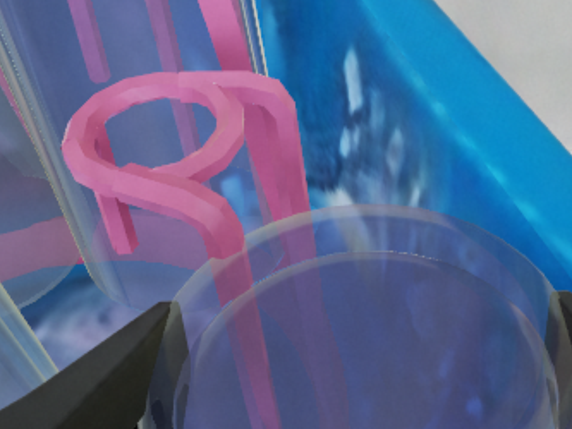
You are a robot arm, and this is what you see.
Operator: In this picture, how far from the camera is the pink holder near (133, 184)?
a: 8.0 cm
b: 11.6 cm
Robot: b
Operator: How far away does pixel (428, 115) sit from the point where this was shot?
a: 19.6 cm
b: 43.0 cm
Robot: a
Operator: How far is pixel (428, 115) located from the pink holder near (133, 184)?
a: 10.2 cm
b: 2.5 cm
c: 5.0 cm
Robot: a
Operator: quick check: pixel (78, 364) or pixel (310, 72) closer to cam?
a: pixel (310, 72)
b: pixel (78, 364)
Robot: b
